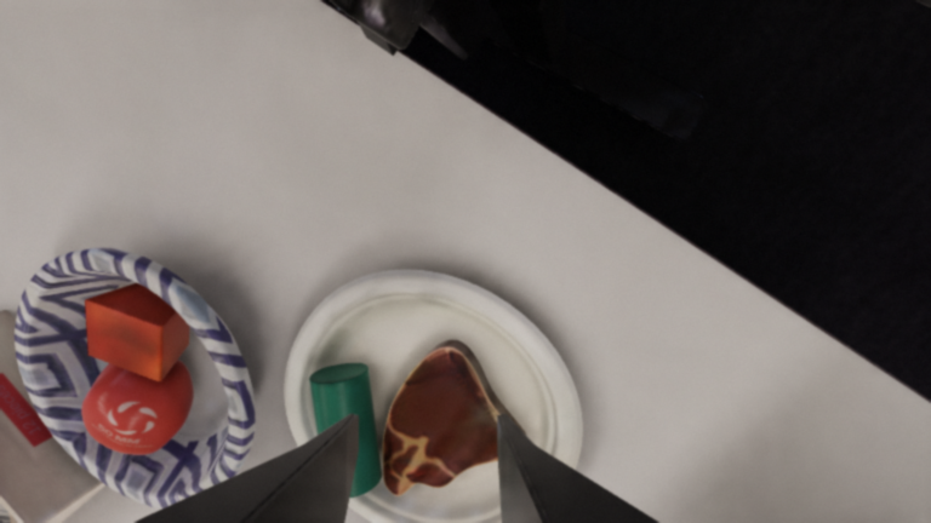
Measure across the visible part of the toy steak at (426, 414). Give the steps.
True span ≈ 5.5 cm
Edge pixels: (404, 381), (464, 471)
Apparent span = √((464 − 404)² + (471 − 381)²) = 108 px
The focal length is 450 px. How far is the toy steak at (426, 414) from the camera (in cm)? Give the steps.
Depth = focal length × true span / apparent span = 450 × 5.5 / 108 = 22.9 cm
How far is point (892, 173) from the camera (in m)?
0.787
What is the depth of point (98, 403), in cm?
22.8
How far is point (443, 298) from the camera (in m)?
0.203
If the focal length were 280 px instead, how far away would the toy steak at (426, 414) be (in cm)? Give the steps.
Depth = focal length × true span / apparent span = 280 × 5.5 / 108 = 14.3 cm
